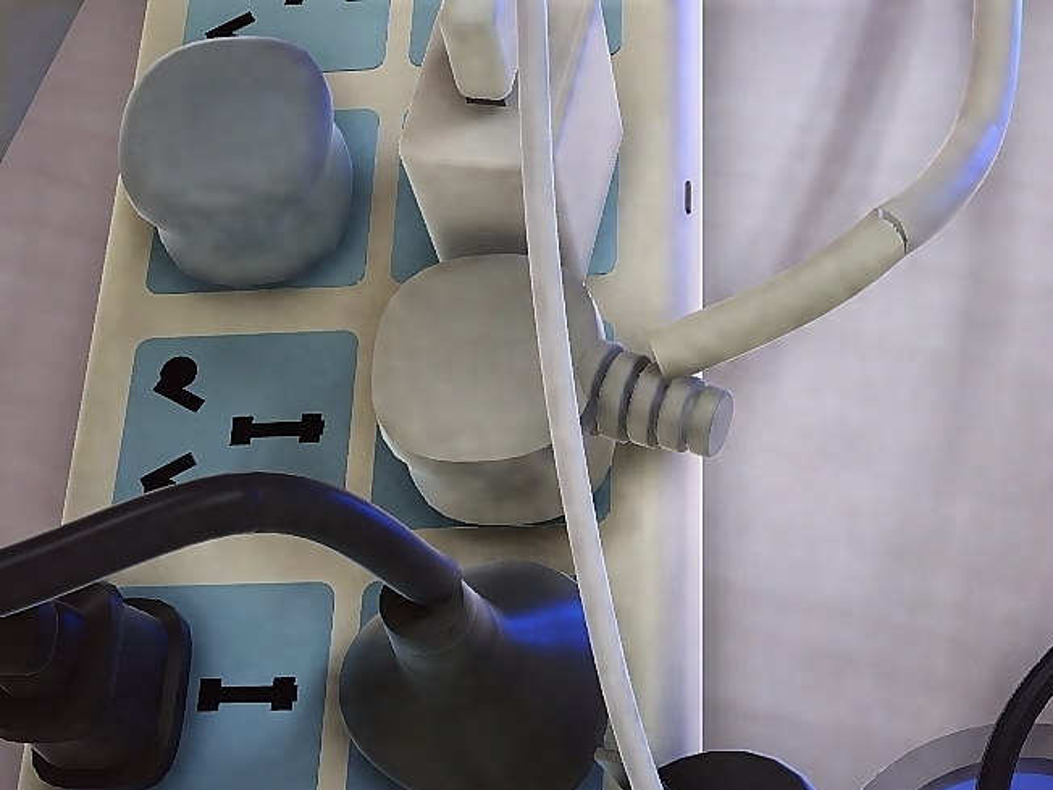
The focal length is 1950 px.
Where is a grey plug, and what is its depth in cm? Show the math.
Position in the image: (283, 173)
Endpoints: (197, 40), (270, 282)
Span in the image = √((270 - 197)² + (282 - 40)²) = 253 px
Actual span ≈ 3.8 cm
Depth = focal length × actual span / span in the image = 1950 × 3.8 / 253 = 29.3 cm
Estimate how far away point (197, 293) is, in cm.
30.4
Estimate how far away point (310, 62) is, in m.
0.295
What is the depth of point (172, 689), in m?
0.268
